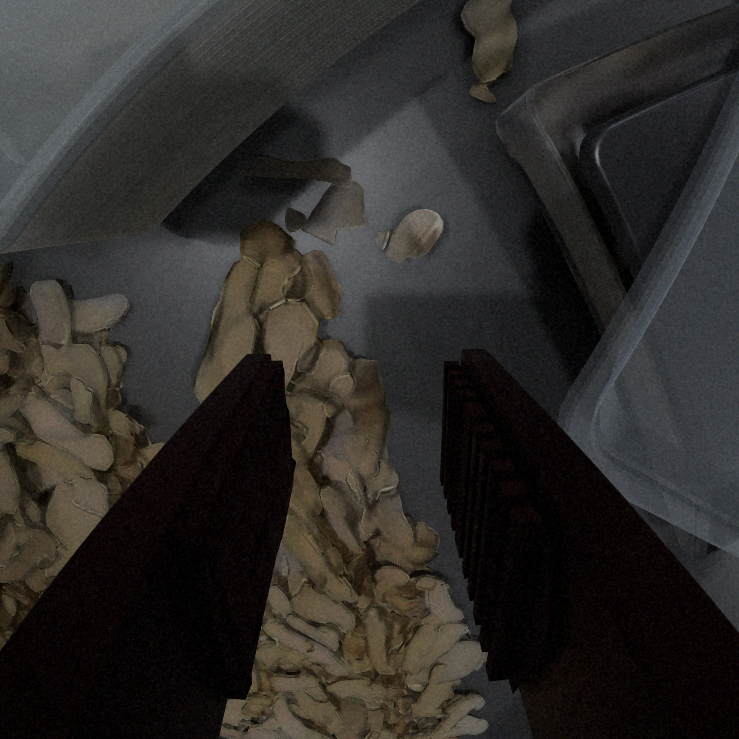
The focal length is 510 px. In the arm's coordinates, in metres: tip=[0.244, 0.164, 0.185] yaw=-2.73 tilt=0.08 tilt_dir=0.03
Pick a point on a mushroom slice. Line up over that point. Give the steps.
Mushroom slice: pixel (496, 16)
Going straight down, the gripper lands at: (394, 286)
Offset right in the image: about 0.046 m
Offset up in the image: about 0.125 m
Image right, in the arm's axes = (cos(yaw), sin(yaw)) = (cos(-2.73), sin(-2.73)) = (-0.916, -0.400)
Image up, in the arm's axes = (-sin(yaw), cos(yaw)) = (0.400, -0.916)
Move = offset right * image right + offset up * image up = 0.046 * (-0.916, -0.400) + 0.125 * (0.400, -0.916) = (0.008, -0.133) m
Goal = tip + move = (0.244, 0.164) + (0.008, -0.133) = (0.252, 0.031) m
Length of the move = sqrt(0.008^2 + (-0.133)^2) = 0.133 m
Already lined up (within 0.02 m)? 0.133 >= 0.02, so no
